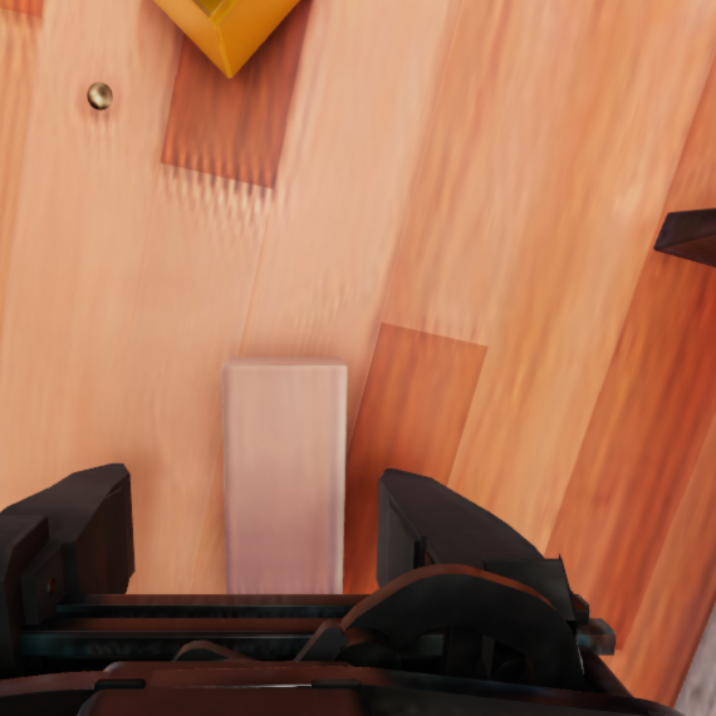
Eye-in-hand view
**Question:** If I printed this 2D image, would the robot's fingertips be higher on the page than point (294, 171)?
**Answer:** no

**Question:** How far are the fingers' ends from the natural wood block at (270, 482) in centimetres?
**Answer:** 1.4 cm

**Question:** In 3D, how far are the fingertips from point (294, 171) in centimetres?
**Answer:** 8.2 cm

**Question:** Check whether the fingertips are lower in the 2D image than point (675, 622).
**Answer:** no

